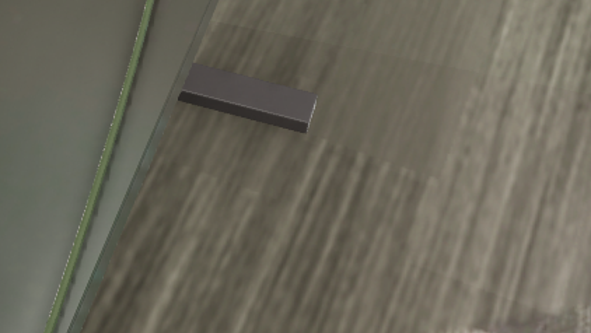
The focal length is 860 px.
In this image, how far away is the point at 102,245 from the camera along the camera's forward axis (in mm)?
409

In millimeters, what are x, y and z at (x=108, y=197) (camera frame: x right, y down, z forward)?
(-96, 16, 425)

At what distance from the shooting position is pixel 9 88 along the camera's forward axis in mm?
457

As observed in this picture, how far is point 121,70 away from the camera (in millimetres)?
471

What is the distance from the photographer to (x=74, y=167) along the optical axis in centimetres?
43.3

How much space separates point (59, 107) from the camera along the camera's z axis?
1.487ft

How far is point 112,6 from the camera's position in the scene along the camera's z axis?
497 millimetres

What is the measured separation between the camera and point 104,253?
1.346 feet

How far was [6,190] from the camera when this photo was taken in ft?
1.381

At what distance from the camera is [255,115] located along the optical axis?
1.545 meters
